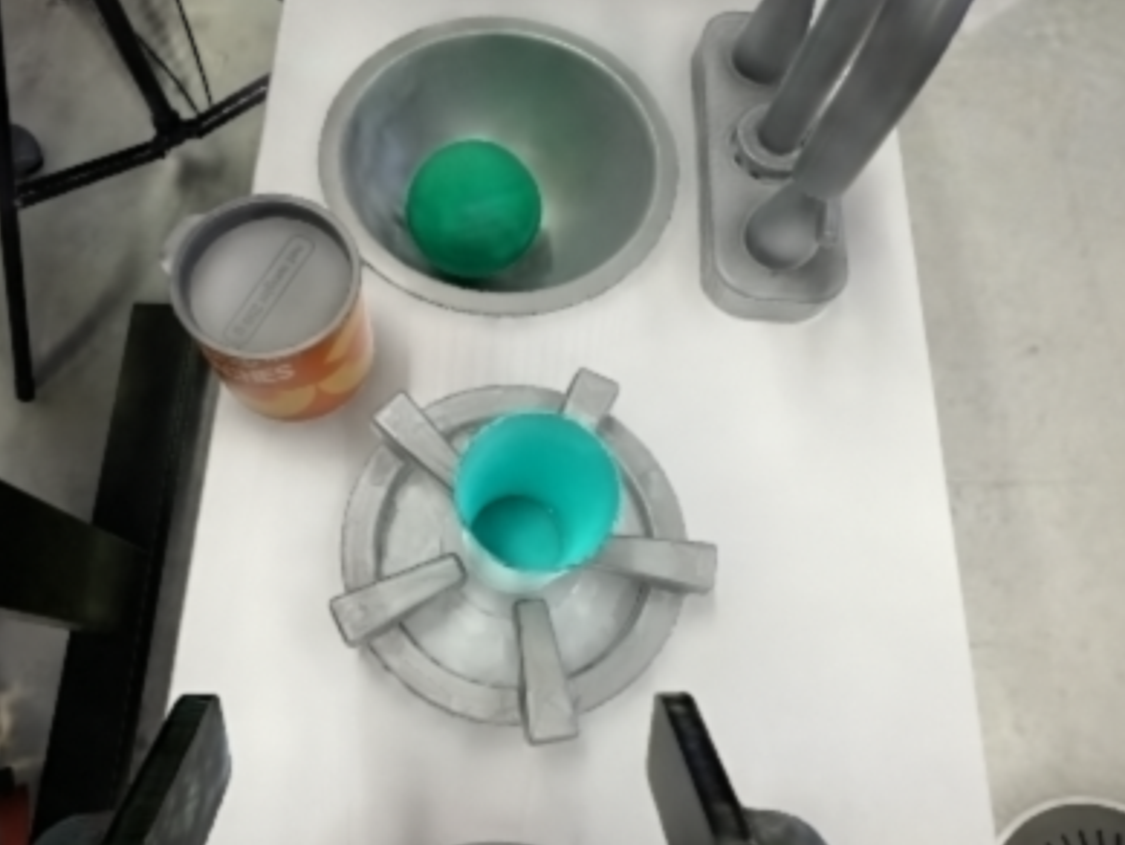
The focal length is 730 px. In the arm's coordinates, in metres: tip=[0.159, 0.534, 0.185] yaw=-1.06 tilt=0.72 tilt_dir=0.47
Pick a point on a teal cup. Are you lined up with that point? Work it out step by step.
Teal cup: at (562, 502)
Spot straight below the gripper: (437, 696)
Error right in the image ≈ 0.044 m
Error up in the image ≈ 0.067 m
Image right, in the arm's axes = (cos(yaw), sin(yaw)) = (cos(-1.06), sin(-1.06)) = (0.489, -0.872)
Image up, in the arm's axes = (-sin(yaw), cos(yaw)) = (0.872, 0.489)
Move = error right × image right + error up × image up = 0.044 × (0.489, -0.872) + 0.067 × (0.872, 0.489) = (0.080, -0.006) m
New position = tip + move = (0.159, 0.534) + (0.080, -0.006) = (0.239, 0.528) m
Length of the move = √(0.080² + (-0.006)²) = 0.080 m
Lined up (within 0.02 m)? 0.080 ≥ 0.02, so no
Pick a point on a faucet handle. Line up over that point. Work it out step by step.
Faucet handle: at (785, 238)
Spot straight below the gripper: (437, 696)
Error right in the image ≈ 0.137 m
Error up in the image ≈ 0.175 m
Image right, in the arm's axes = (cos(yaw), sin(yaw)) = (cos(-1.06), sin(-1.06)) = (0.489, -0.872)
Image up, in the arm's axes = (-sin(yaw), cos(yaw)) = (0.872, 0.489)
Move = error right × image right + error up × image up = 0.137 × (0.489, -0.872) + 0.175 × (0.872, 0.489) = (0.220, -0.034) m
New position = tip + move = (0.159, 0.534) + (0.220, -0.034) = (0.379, 0.500) m
Length of the move = √(0.220² + (-0.034)²) = 0.223 m
Lined up before the move (within 0.02 m)? 0.223 ≥ 0.02, so no
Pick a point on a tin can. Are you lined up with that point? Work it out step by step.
Tin can: at (302, 383)
Spot straight below the gripper: (437, 696)
Error right in the image ≈ -0.050 m
Error up in the image ≈ 0.108 m
Image right, in the arm's axes = (cos(yaw), sin(yaw)) = (cos(-1.06), sin(-1.06)) = (0.489, -0.872)
Image up, in the arm's axes = (-sin(yaw), cos(yaw)) = (0.872, 0.489)
Move = error right × image right + error up × image up = -0.050 × (0.489, -0.872) + 0.108 × (0.872, 0.489) = (0.070, 0.096) m
New position = tip + move = (0.159, 0.534) + (0.070, 0.096) = (0.229, 0.630) m
Length of the move = √(0.070² + 0.096²) = 0.119 m
Lined up (within 0.02 m)? 0.119 ≥ 0.02, so no
